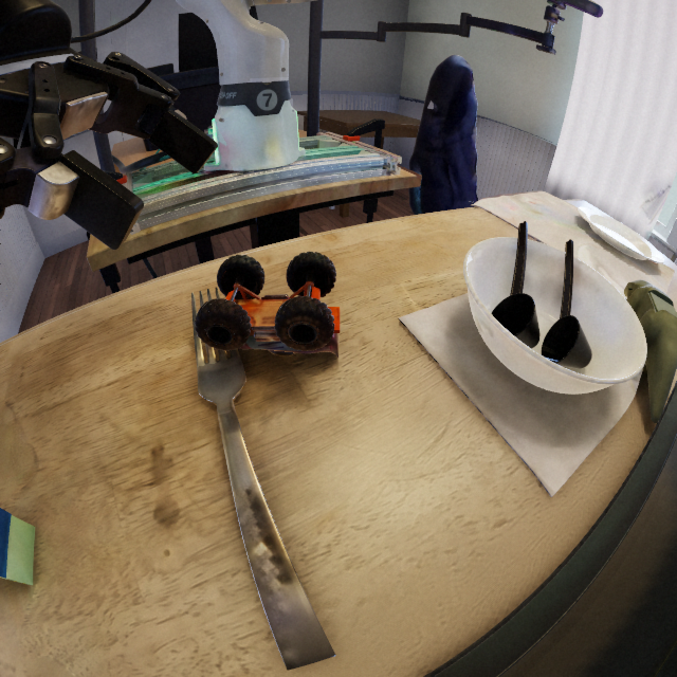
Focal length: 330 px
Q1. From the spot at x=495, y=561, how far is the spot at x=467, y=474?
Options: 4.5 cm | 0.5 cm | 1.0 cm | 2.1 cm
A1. 4.5 cm

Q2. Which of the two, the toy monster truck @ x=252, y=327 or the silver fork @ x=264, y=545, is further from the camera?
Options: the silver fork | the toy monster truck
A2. the toy monster truck

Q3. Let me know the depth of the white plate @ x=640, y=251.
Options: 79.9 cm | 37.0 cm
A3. 37.0 cm

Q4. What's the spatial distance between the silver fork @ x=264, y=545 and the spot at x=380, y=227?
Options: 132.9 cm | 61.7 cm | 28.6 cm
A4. 28.6 cm

